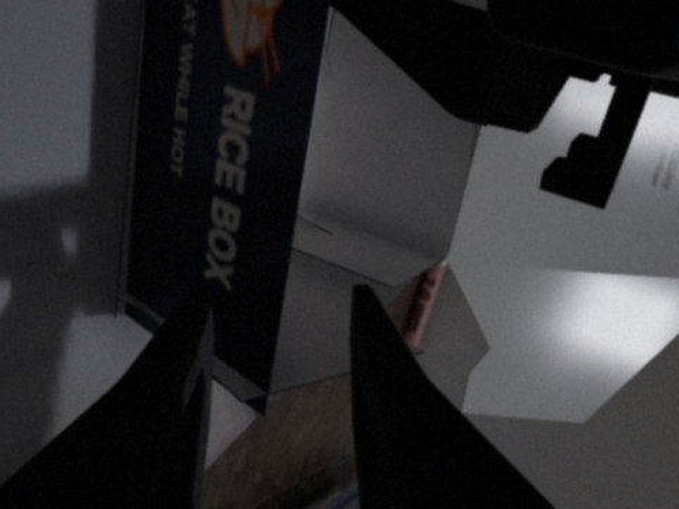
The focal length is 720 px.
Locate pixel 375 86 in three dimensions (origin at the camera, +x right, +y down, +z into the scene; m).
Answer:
(0.012, -0.057, 0.246)

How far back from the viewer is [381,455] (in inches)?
3.79

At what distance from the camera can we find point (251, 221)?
0.448ft

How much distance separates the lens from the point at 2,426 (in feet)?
0.474

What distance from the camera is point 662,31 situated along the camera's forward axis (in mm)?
64

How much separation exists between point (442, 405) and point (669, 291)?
214 millimetres

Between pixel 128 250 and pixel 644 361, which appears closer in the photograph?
pixel 128 250

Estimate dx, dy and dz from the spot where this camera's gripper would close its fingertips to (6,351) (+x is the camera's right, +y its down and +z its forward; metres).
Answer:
(-0.057, 0.010, 0.010)

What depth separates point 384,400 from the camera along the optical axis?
9.5 centimetres

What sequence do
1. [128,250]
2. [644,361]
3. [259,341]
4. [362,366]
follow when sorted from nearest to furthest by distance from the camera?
[362,366], [259,341], [128,250], [644,361]

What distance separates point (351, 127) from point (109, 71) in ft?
0.377

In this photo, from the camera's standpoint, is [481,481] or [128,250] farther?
[128,250]

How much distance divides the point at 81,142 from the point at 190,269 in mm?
35

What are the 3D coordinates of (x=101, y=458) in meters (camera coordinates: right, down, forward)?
(-0.027, 0.024, 0.082)

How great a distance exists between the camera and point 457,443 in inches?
3.41

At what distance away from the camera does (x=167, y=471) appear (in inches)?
4.63

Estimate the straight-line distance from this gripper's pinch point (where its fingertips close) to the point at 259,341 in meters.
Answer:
0.010

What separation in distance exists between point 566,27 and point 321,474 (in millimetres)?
450

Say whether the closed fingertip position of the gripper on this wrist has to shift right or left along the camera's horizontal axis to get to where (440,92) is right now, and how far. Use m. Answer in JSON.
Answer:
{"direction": "right", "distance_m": 0.032}

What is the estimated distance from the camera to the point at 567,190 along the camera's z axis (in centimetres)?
14.6

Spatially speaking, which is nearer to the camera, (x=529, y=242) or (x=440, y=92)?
(x=440, y=92)

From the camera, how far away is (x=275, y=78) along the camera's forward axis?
0.414ft

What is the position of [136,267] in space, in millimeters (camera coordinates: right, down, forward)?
(-48, 3, 169)

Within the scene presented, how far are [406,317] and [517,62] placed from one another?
45.4cm

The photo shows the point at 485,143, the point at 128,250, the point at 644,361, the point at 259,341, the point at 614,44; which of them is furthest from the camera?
the point at 644,361

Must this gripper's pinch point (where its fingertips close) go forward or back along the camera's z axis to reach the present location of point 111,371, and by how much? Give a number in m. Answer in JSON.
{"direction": "forward", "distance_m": 0.038}

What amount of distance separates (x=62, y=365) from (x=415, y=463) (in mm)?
105
